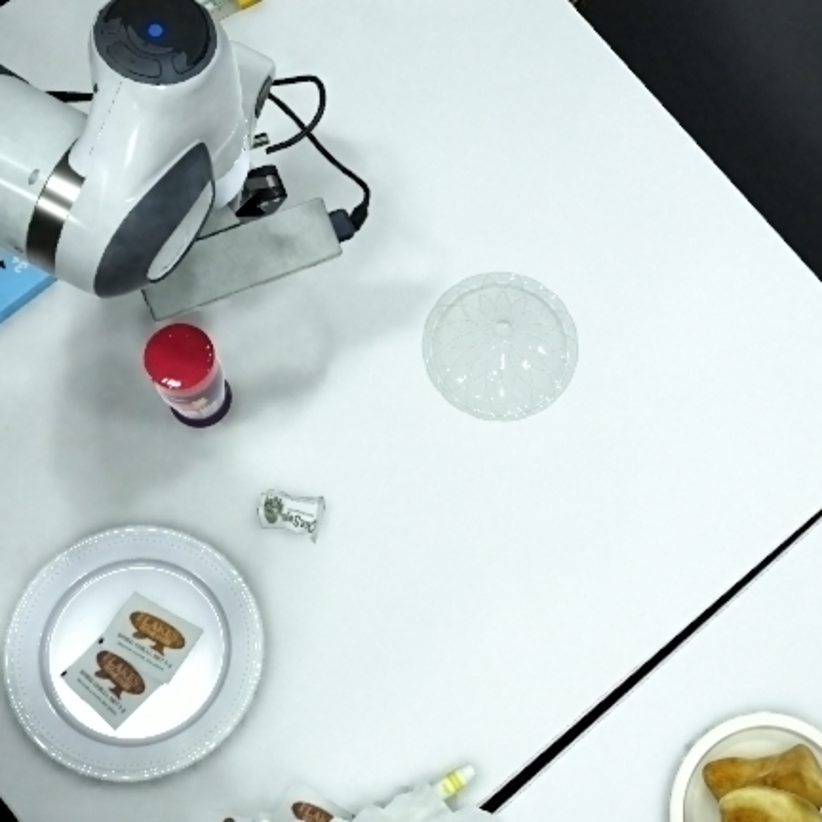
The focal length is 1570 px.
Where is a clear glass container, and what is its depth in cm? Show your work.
Pixel: (499, 341)
Endpoints: (422, 347), (578, 347)
Size in the image = 578 - 422 = 156 px
Physical size: about 12.5 cm
Distance from the camera = focal length * physical size / size in the image = 1570 * 12.5 / 156 = 125.8 cm
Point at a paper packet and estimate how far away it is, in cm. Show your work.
Pixel: (280, 514)
Endpoints: (259, 505), (321, 521)
Size in the image = sqrt((321 - 259)^2 + (521 - 505)^2) = 64 px
Physical size: about 4.9 cm
Distance from the camera = focal length * physical size / size in the image = 1570 * 4.9 / 64 = 120.2 cm
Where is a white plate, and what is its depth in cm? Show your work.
Pixel: (215, 682)
Endpoints: (39, 747), (227, 559)
Size in the image = sqrt((227 - 39)^2 + (747 - 559)^2) = 266 px
Physical size: about 19.0 cm
Distance from the camera = focal length * physical size / size in the image = 1570 * 19.0 / 266 = 112.1 cm
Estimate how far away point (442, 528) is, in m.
1.24
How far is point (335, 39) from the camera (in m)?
1.33
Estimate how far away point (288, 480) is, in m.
1.23
